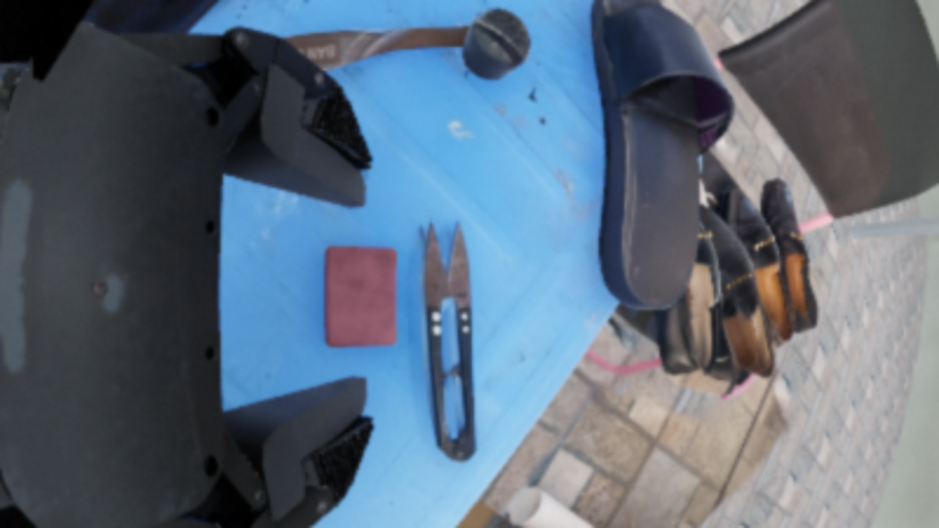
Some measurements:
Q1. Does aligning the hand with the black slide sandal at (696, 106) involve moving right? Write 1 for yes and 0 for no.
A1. 1

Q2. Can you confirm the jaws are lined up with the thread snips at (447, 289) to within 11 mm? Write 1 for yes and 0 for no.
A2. 0

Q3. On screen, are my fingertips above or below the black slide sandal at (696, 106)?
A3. below

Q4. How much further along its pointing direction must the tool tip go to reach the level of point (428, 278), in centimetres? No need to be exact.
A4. 4 cm

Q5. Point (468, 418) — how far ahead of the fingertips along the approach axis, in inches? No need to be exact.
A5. 2 in

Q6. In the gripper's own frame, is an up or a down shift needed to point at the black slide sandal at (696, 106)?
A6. up

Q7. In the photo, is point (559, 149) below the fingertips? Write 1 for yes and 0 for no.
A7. 0

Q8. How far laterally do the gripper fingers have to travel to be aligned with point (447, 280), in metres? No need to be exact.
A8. right 0.02 m

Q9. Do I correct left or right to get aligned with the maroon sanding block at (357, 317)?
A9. left

